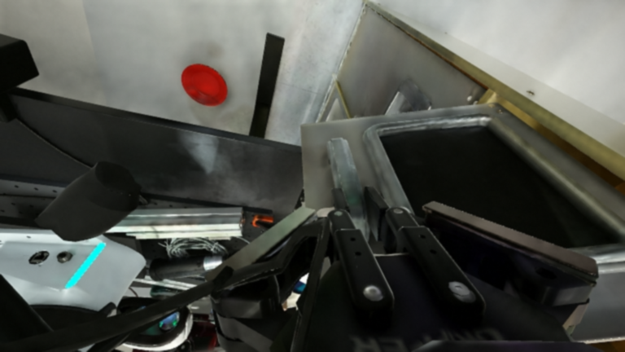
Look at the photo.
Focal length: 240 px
Find which of the spot at <615, 91> and the red plate at pixel <197, 86> lies farther from the camera.
Options: the red plate at pixel <197, 86> | the spot at <615, 91>
=> the spot at <615, 91>
How far into the scene is the spot at <37, 201>, counting from the camera?
Options: 87.8 centimeters | 40.7 centimeters | 8.8 centimeters | 18.9 centimeters
=> 40.7 centimeters
The red plate at pixel <197, 86> and the spot at <527, 290>: distance?
Options: 113.0 centimeters | 201.9 centimeters | 63.2 centimeters | 360.7 centimeters
=> 113.0 centimeters
How far away from the viewer does the spot at <101, 166> sit?
Options: 4.7 centimeters | 6.7 centimeters
=> 6.7 centimeters
Distance of the spot at <531, 53> from the lens?
Options: 99.4 centimeters | 157.8 centimeters
=> 99.4 centimeters
I need to know if the spot at <370, 54> is closer than 34 centimeters to the camera.
Options: No | Yes
=> No
